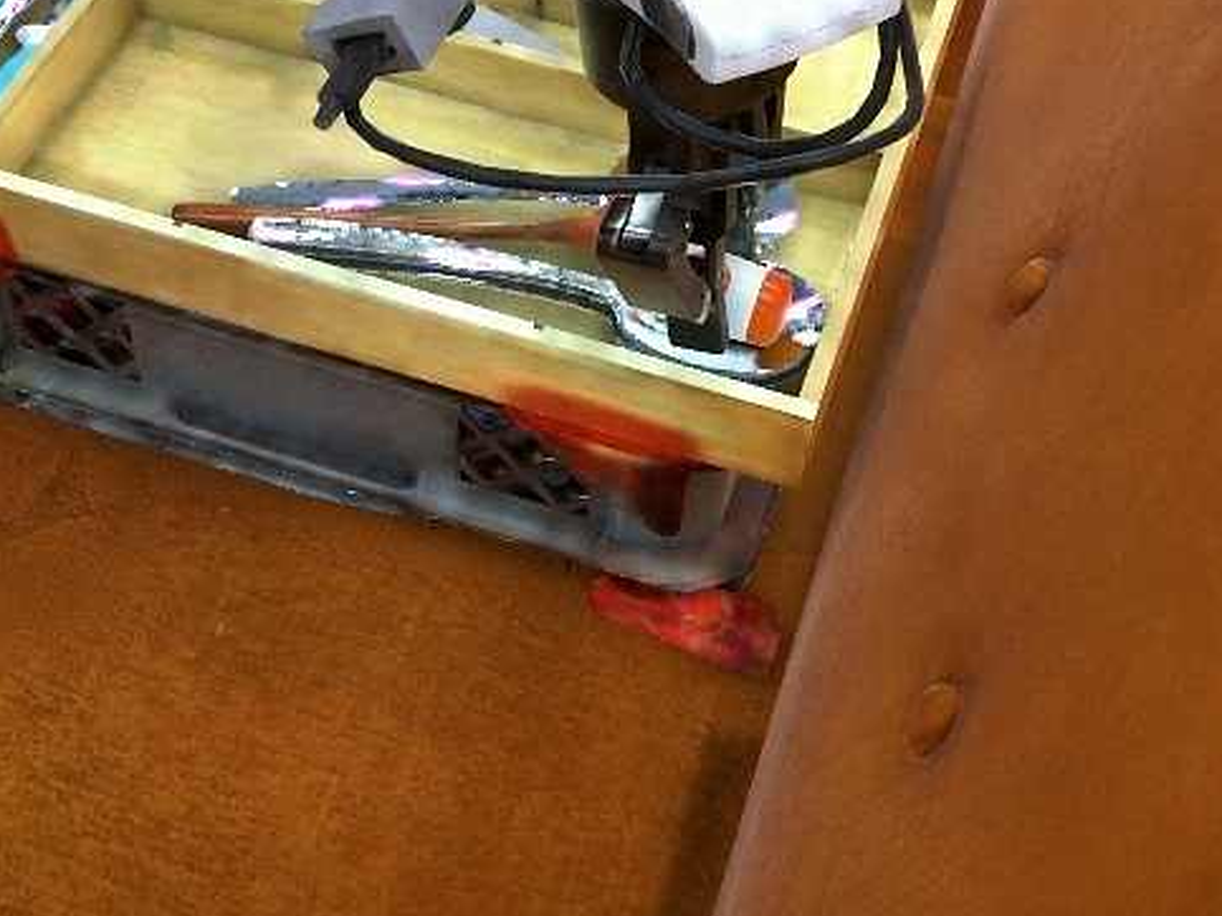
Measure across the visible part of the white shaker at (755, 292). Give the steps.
True size ≈ 2.9 cm
Edges: (743, 341), (762, 266)
Apparent size = sqrt((762 - 743)^2 + (341 - 266)^2) = 77 px
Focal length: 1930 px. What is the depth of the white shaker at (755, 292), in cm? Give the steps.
Depth = focal length * true size / apparent size = 1930 * 2.9 / 77 = 72.7 cm
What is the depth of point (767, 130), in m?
0.699
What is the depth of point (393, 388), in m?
0.806
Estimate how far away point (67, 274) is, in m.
0.804
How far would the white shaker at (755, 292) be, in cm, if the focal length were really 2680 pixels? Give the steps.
Depth = focal length * true size / apparent size = 2680 * 2.9 / 77 = 100.9 cm
